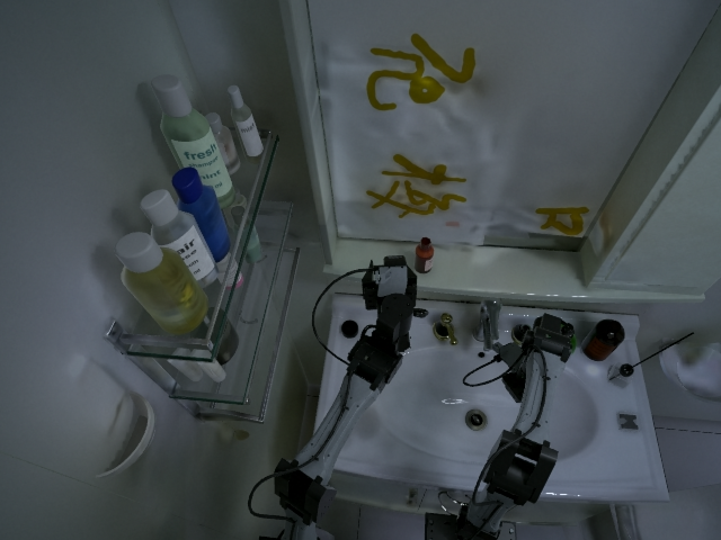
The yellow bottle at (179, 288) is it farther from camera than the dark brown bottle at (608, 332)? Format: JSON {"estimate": false}
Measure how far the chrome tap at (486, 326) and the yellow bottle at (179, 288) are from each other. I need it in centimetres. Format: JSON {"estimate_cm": 86.9}
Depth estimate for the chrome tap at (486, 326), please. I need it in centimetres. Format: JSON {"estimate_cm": 129.0}
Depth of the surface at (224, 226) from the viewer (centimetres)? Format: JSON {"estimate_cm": 76.1}
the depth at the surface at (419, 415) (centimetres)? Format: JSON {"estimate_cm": 142.3}
